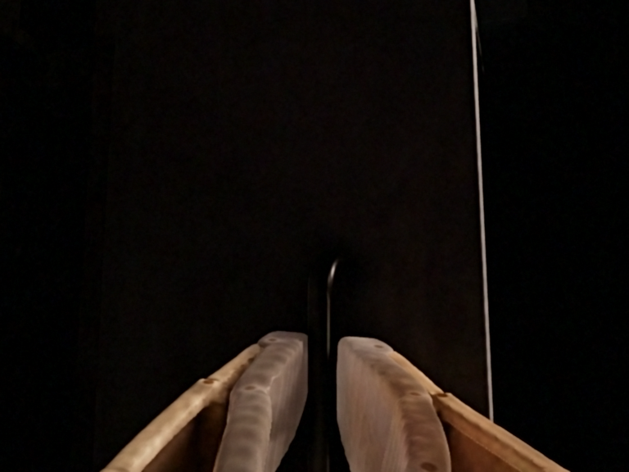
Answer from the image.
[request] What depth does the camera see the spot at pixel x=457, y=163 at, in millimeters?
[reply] 202 mm
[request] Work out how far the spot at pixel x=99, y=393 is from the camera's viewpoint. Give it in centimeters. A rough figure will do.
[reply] 23 cm
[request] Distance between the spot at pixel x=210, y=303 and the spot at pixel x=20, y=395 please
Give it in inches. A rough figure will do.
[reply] 26 in
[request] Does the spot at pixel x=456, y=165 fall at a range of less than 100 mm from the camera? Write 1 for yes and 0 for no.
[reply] 0
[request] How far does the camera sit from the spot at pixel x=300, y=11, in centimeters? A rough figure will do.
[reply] 23 cm
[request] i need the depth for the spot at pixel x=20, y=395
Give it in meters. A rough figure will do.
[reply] 0.77 m
